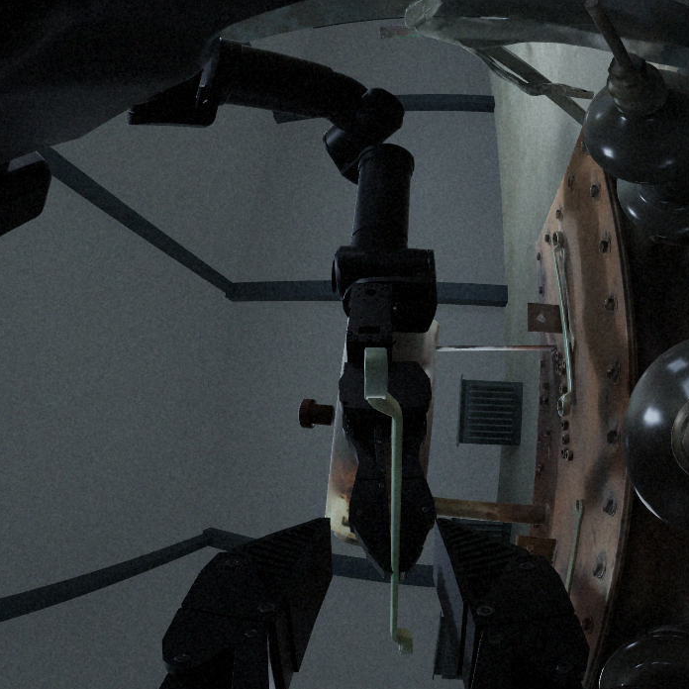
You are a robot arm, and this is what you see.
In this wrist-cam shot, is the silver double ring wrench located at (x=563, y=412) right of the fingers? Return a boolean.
true

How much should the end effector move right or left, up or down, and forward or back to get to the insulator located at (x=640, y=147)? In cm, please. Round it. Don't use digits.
nineteen centimetres right, twenty-four centimetres up and five centimetres forward

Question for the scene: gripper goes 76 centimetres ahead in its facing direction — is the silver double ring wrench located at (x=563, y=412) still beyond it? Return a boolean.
false

